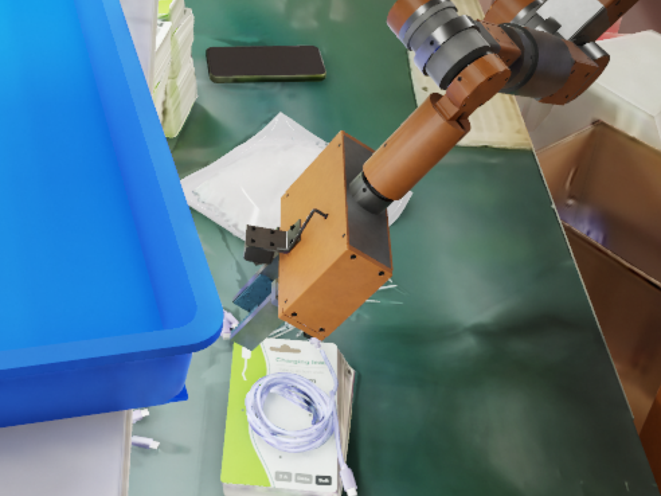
From this vantage point, how far off is the spot at (194, 239)? Roughly is fine. Don't use digits.
forty-nine centimetres

How far off is the black phone at (284, 69) from the coiled purple cable at (311, 391)? Roughly is fine. Don't use digits.
sixty-one centimetres

How far is it from the spot at (194, 239) over to the spot at (55, 239)? Roughly is fine. Don't use digits.
ten centimetres

Not the pixel distance, the real one: how far is the spot at (62, 110) from the spot at (403, 152)? Roughly is fine. Don't use digits.
thirty centimetres

